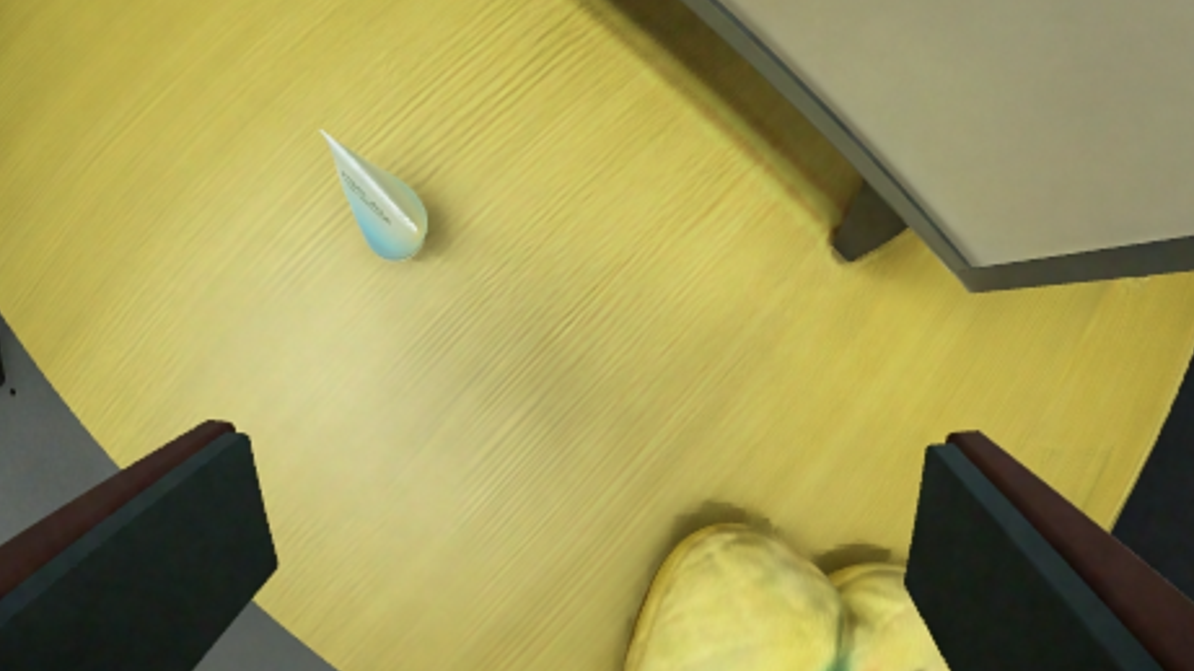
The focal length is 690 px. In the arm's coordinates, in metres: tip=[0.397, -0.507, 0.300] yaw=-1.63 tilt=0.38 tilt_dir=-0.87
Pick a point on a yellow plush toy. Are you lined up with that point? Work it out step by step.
Yellow plush toy: pixel (799, 661)
Going straight down, the gripper lands at: (491, 370)
Gap right in the picture ≈ 0.143 m
Gap up in the picture ≈ -0.149 m
Picture right, in the arm's axes = (cos(yaw), sin(yaw)) = (cos(-1.63), sin(-1.63)) = (-0.059, -0.998)
Picture up, in the arm's axes = (-sin(yaw), cos(yaw)) = (0.998, -0.059)
Move = gap right * picture right + gap up * picture up = 0.143 * (-0.059, -0.998) + (-0.149) * (0.998, -0.059) = (-0.157, -0.134) m
Target = tip + move = (0.397, -0.507) + (-0.157, -0.134) = (0.240, -0.641) m
Length of the move = sqrt((-0.157)^2 + (-0.134)^2) = 0.206 m
Lined up (within 0.02 m)? 0.206 >= 0.02, so no
